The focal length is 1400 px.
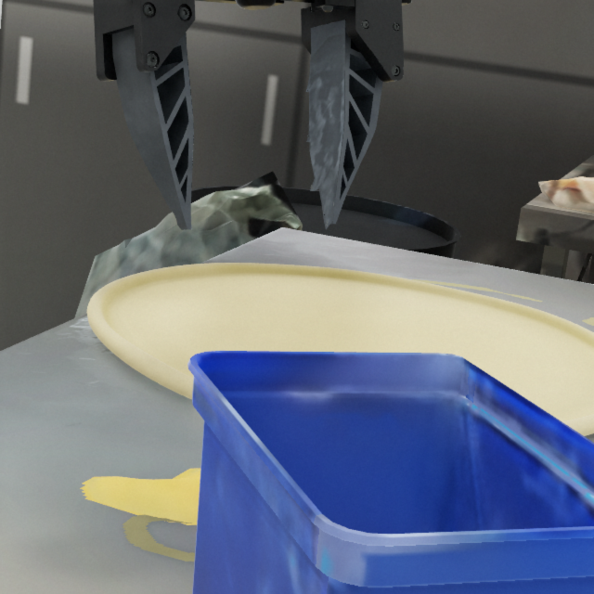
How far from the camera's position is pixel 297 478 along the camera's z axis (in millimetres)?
474

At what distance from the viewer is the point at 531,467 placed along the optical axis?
1.440 ft

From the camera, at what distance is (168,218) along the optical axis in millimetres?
1735

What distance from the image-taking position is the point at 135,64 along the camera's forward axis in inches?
20.00

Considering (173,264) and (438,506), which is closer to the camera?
(438,506)

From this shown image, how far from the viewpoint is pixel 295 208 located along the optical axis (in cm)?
212.3

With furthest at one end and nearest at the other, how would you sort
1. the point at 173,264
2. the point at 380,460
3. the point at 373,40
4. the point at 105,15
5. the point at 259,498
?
1. the point at 173,264
2. the point at 373,40
3. the point at 105,15
4. the point at 380,460
5. the point at 259,498

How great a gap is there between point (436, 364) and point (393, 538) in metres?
0.161

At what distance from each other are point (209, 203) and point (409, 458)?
1242 millimetres

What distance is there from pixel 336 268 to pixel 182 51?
1.704ft

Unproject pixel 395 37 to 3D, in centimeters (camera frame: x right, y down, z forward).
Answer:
(3.9, -10.3, 55.9)

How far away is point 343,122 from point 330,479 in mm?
152

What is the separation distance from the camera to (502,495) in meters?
0.455

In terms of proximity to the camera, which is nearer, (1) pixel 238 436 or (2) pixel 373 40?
(1) pixel 238 436

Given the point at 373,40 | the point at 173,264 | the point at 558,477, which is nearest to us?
the point at 558,477

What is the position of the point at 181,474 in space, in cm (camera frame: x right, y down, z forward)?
(-5.2, 8.0, 63.1)

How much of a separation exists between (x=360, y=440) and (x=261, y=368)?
4.4 cm

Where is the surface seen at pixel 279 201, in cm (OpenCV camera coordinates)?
(-2.1, -11.7, 171.9)

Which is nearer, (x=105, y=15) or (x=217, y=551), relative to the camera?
(x=217, y=551)

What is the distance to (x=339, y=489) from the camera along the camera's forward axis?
1.577 ft

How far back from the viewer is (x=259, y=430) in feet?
1.525

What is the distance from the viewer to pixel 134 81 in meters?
0.512
